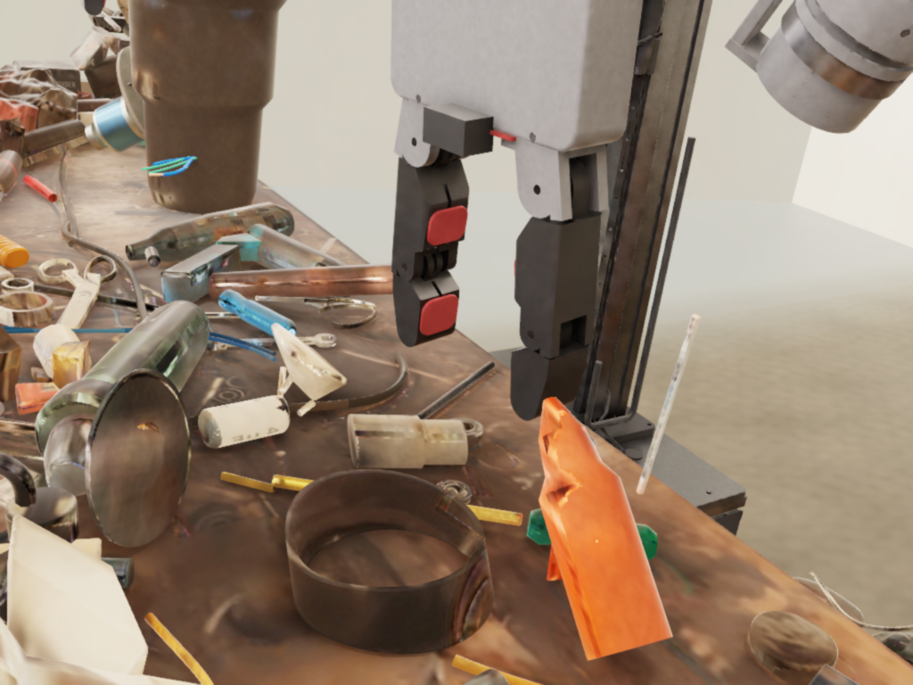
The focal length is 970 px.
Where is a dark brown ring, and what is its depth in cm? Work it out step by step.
Pixel: (333, 606)
Edge pixels: (290, 575), (485, 547)
Apparent size = √((485 − 290)² + (575 − 547)²) = 197 px
Actual size ≈ 11.2 cm
Distance = focal length × actual size ÷ apparent size = 970 × 11.2 ÷ 197 = 55.1 cm
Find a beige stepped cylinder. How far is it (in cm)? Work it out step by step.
Pixel: (383, 448)
Edge pixels: (348, 440), (467, 443)
Apparent size = √((467 − 348)² + (443 − 440)²) = 119 px
Actual size ≈ 8.3 cm
Distance = focal length × actual size ÷ apparent size = 970 × 8.3 ÷ 119 = 67.7 cm
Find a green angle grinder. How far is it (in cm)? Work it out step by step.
Pixel: (124, 400)
Edge pixels: (43, 407), (190, 428)
Apparent size = √((190 − 43)² + (428 − 407)²) = 148 px
Actual size ≈ 8.9 cm
Distance = focal length × actual size ÷ apparent size = 970 × 8.9 ÷ 148 = 58.3 cm
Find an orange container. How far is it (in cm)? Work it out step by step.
Pixel: (573, 498)
Edge pixels: (543, 406), (624, 651)
Apparent size = √((624 − 543)² + (651 − 406)²) = 258 px
Actual size ≈ 14.3 cm
Distance = focal length × actual size ÷ apparent size = 970 × 14.3 ÷ 258 = 53.8 cm
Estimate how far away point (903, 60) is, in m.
0.517
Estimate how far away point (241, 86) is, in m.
1.094
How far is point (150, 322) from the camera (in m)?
0.732
